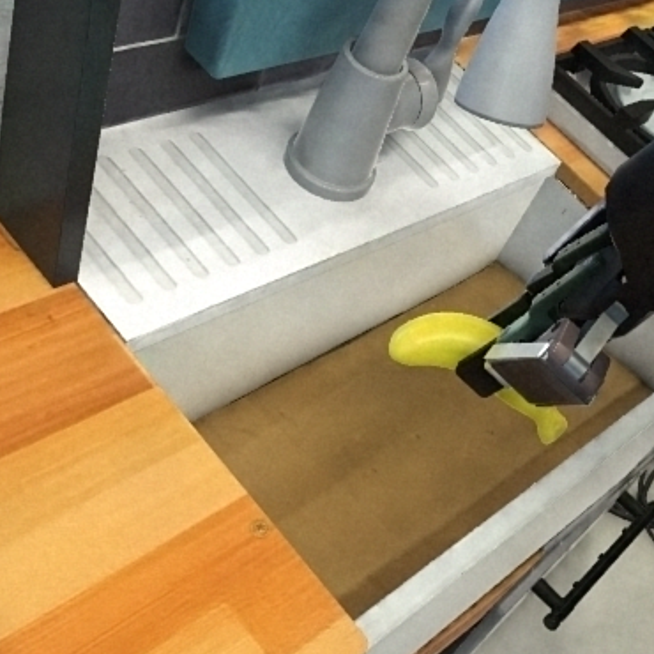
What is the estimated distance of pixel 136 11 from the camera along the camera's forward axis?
47.3 cm

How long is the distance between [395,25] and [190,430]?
0.209 meters

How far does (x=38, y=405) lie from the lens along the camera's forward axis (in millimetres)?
406

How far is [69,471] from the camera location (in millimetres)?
392

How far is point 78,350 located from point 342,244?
5.96 inches

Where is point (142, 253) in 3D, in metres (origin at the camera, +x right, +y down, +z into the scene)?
(-0.083, -0.033, 0.474)

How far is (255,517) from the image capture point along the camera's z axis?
15.89 inches

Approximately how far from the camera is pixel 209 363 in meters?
0.515

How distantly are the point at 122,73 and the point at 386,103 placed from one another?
0.414 ft

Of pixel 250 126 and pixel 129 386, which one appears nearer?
pixel 129 386

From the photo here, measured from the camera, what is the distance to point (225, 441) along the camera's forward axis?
0.550m

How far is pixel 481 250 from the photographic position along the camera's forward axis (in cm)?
66.9

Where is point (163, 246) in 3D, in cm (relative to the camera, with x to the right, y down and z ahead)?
(-7.5, -3.7, 48.1)

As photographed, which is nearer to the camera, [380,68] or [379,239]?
[380,68]

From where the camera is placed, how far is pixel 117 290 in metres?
0.455

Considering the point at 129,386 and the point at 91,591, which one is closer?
the point at 91,591

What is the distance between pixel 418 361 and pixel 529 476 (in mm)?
118

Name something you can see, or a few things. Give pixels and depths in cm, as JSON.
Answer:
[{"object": "yellow banana", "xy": [444, 329], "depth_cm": 49.6}, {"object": "grey tap lever", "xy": [439, 60], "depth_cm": 53.8}]
